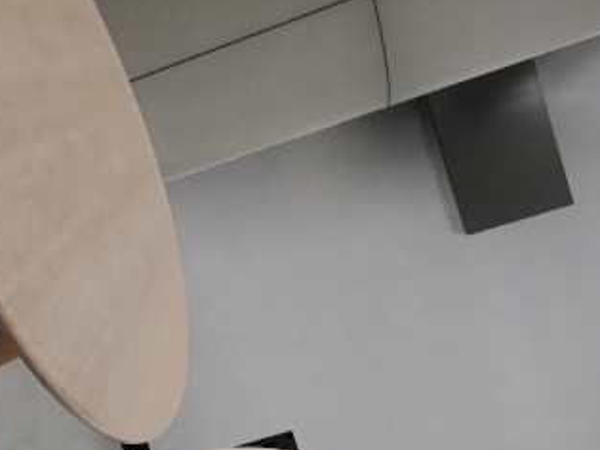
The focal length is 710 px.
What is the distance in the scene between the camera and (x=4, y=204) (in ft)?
2.317

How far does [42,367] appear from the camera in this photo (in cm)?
67.5

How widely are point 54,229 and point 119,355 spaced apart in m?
0.192

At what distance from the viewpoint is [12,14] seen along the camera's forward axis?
35.64 inches

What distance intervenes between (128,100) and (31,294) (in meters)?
0.772

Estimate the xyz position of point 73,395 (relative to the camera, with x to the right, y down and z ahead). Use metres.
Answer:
(-0.243, 0.181, 0.724)

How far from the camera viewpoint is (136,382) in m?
0.931

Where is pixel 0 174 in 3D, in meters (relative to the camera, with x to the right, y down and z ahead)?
(-0.316, -0.054, 0.720)

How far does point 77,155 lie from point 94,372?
1.104 ft

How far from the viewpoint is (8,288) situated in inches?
25.83

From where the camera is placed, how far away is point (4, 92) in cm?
79.9

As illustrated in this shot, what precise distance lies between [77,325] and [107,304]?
12.4cm

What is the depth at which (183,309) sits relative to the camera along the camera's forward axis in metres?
1.317

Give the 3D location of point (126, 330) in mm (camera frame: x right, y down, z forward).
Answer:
(-243, 146, 959)

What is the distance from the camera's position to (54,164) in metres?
0.884

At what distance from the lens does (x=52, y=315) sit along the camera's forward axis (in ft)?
2.412
